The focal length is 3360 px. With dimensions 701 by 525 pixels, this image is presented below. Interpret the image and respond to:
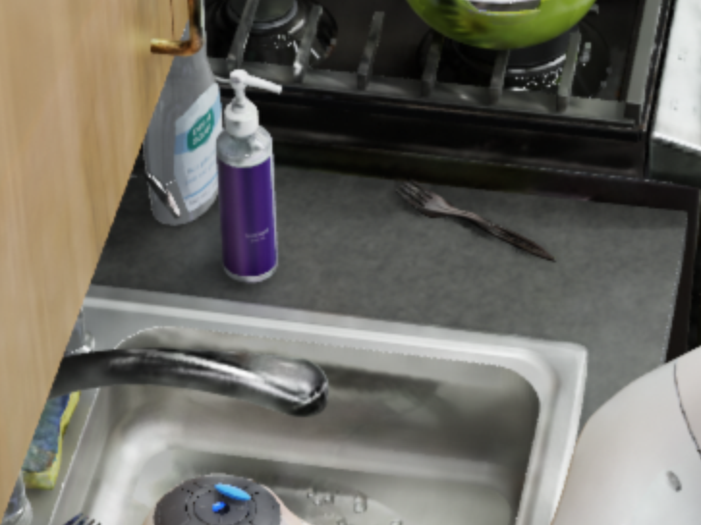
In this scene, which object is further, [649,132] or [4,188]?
[649,132]

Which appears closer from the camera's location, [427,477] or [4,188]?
[4,188]

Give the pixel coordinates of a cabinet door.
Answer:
(28,99)

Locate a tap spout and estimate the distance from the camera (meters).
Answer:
[107,367], 2.513 meters

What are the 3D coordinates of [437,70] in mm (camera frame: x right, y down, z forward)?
(77, -171, 2995)

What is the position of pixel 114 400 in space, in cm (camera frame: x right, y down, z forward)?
(-19.9, 11.7, 284.4)

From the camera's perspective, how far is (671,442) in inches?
72.31

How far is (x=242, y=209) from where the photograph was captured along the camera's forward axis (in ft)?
9.18

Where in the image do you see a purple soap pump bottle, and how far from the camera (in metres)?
[252,222], 2.809 metres

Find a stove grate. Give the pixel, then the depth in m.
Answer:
(560, 109), 2.881 m

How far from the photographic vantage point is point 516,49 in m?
2.97

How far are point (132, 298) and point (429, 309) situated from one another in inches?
9.90

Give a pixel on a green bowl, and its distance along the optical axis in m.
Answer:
(456, 20), 2.849 m

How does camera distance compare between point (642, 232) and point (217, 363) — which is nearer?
point (217, 363)

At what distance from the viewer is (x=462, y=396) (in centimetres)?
281.3

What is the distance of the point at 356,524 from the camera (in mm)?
2818

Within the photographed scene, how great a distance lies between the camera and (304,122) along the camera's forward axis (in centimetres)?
293.4

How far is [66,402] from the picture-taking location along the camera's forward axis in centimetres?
271.3

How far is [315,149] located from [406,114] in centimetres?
9.5

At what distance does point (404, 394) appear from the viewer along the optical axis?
2.83m

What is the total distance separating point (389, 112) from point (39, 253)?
0.96 metres

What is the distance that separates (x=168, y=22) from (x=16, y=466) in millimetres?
397
